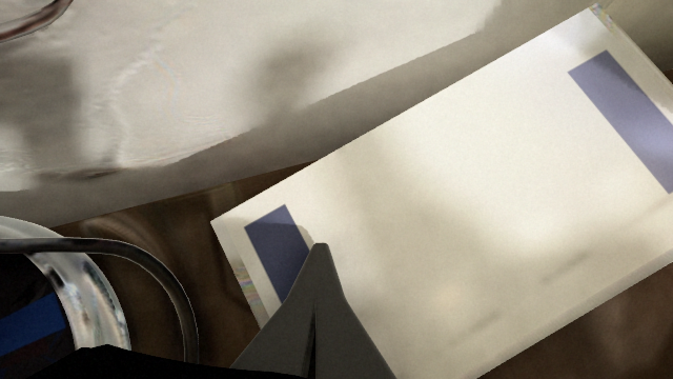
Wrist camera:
viewer distance to point [272, 218] (inches): 5.6
point [342, 185] distance to camera (inches): 5.6
point [253, 258] z-depth (inches): 5.4
